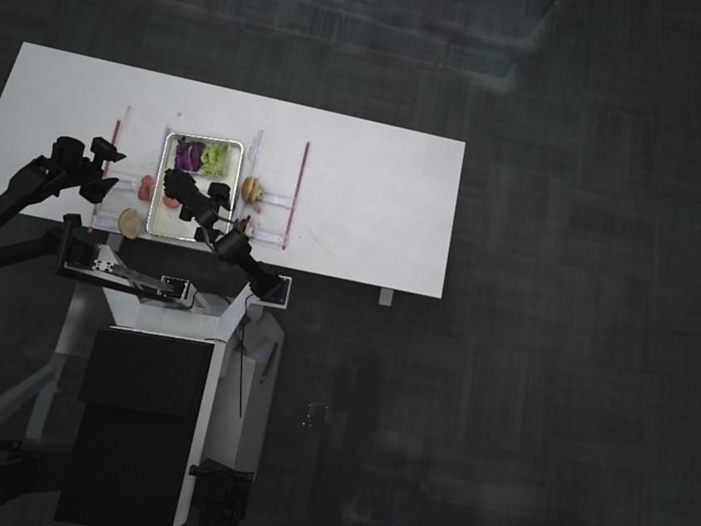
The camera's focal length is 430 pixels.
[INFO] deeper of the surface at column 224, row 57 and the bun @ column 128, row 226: The surface at column 224, row 57.
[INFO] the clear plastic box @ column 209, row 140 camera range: 1.50 m.
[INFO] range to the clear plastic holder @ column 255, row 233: 1.47 m.
